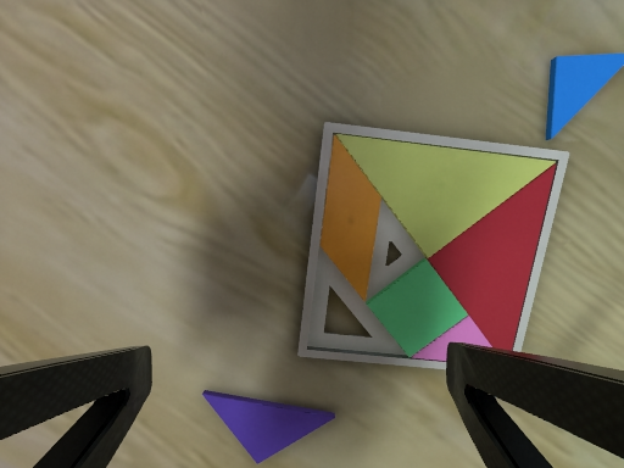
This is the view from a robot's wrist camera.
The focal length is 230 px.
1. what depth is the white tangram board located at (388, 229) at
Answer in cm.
12.4
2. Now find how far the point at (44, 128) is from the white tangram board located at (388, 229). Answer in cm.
18.8
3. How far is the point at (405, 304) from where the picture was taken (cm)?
12.5
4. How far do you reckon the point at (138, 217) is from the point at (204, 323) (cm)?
6.9
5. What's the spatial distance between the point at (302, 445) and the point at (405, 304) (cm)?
11.1
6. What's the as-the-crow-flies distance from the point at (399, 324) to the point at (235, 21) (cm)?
18.0
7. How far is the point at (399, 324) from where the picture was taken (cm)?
12.7
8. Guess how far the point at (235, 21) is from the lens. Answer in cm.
11.3
